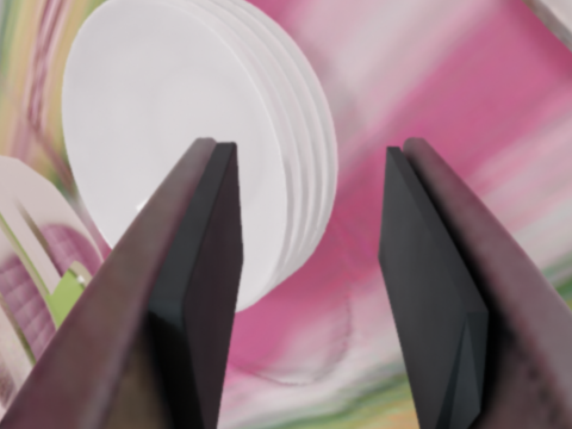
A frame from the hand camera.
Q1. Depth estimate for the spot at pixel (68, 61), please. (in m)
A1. ~0.116 m.

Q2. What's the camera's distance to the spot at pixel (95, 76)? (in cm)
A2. ~12.3 cm.

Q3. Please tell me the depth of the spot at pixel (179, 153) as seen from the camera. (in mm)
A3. ~131 mm.

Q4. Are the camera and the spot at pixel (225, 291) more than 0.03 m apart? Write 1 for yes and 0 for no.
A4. 1

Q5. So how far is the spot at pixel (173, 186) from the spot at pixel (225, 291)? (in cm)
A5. ~1.5 cm.

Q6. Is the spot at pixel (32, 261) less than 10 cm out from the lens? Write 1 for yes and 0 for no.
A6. 0

